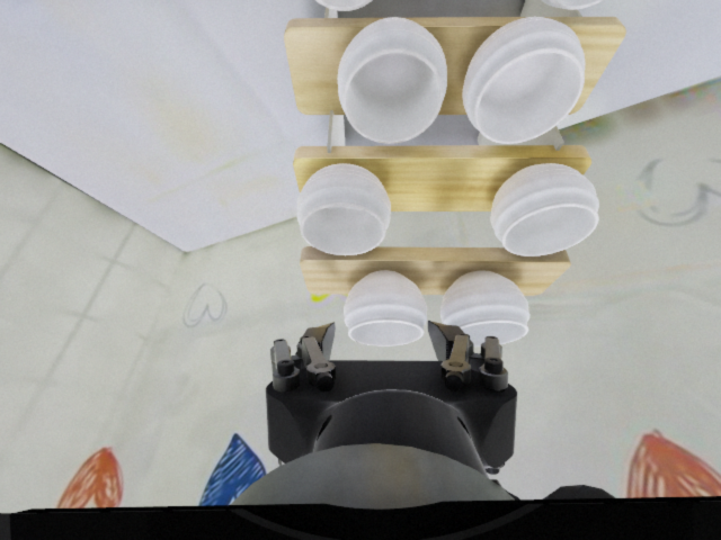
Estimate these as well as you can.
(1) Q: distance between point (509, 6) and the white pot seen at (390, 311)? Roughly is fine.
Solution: 26 cm.
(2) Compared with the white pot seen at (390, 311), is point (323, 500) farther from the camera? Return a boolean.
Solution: False
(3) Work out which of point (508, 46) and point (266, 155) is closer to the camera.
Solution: Point (508, 46).
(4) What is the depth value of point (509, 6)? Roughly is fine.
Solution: 26 cm.
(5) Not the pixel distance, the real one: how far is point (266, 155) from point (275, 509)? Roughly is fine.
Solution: 41 cm.
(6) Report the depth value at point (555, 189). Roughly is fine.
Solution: 19 cm.
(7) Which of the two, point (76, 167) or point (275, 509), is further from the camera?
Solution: Point (76, 167).
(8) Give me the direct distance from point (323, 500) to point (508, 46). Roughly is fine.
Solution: 20 cm.
